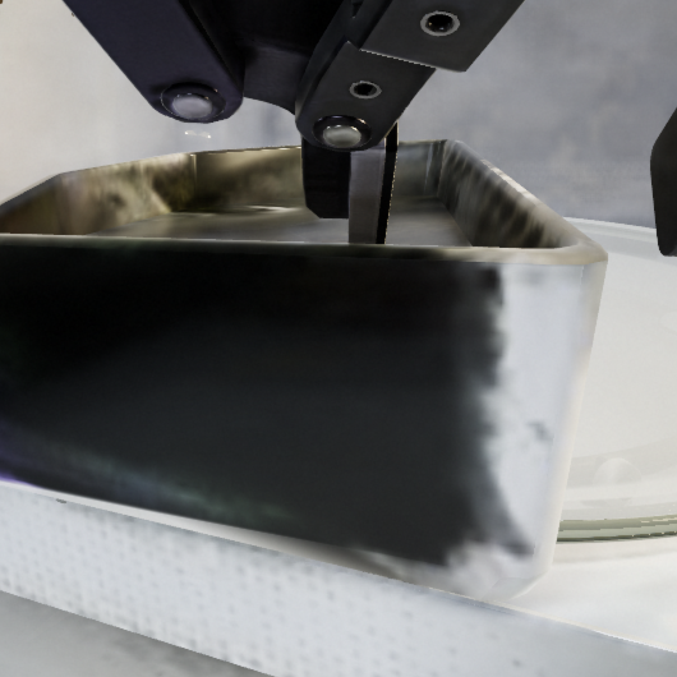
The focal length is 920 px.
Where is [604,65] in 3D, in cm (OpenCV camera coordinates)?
(11.0, -11.3, 38.2)

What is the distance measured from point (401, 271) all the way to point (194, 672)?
129mm

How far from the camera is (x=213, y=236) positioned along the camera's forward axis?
0.722 ft

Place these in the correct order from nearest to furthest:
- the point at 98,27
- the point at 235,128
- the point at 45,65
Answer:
the point at 98,27
the point at 45,65
the point at 235,128

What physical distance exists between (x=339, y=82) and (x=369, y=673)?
0.385ft

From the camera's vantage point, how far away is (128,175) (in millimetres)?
245

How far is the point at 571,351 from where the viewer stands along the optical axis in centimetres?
11.9

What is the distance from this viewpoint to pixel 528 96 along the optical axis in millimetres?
398

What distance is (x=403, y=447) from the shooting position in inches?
5.11

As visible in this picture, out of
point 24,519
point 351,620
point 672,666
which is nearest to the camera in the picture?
point 672,666

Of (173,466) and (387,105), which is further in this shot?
(173,466)

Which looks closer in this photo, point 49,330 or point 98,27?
point 98,27

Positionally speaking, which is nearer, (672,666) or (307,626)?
(672,666)

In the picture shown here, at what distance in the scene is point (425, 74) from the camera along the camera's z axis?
10.3 centimetres

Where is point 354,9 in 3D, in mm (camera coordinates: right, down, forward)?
(2, -35, 96)

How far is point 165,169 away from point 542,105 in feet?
0.658

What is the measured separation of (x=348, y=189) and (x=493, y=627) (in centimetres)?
8.0

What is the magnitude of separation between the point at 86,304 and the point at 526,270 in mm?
69

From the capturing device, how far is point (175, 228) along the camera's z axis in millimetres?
234

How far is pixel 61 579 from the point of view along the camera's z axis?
20.4 centimetres

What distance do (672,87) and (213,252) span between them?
30.0cm

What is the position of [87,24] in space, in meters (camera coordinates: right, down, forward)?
(-0.026, -0.033, 0.096)

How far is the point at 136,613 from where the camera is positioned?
197 millimetres
